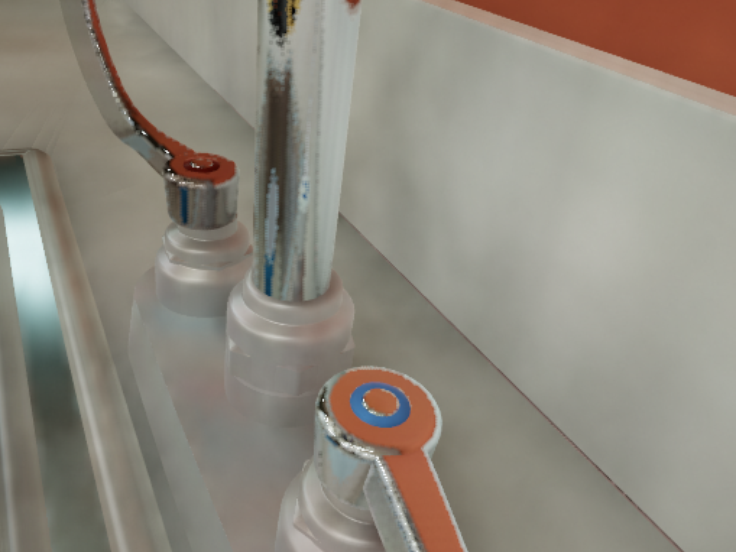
Who's farther from the camera here, the faucet handle @ (365,425) or the faucet spout @ (302,164)?
[1] the faucet handle [2] the faucet spout
=> [2]
How far does the camera sit from point (496,263)?
[1] 0.448 metres [2] 0.045 metres [3] 0.208 metres [4] 0.096 metres
=> [3]
i need the depth for point (127,214)
[1] 0.402 metres [2] 0.273 metres [3] 0.186 metres
=> [2]
Say the depth of point (223,182).
[1] 0.164 metres [2] 0.339 metres [3] 0.079 metres [4] 0.702 metres
=> [1]
Please tell me the depth of point (649,363) as seen from the camera.
[1] 0.092 metres [2] 0.030 metres [3] 0.052 metres [4] 0.161 metres
=> [4]
Which one is deeper in the image, point (159,68) or point (317,138)?
[1] point (159,68) [2] point (317,138)
=> [1]
what is distance of point (349,398) to the camera
[1] 0.058 metres [2] 0.021 metres [3] 0.096 metres [4] 0.034 metres
=> [3]
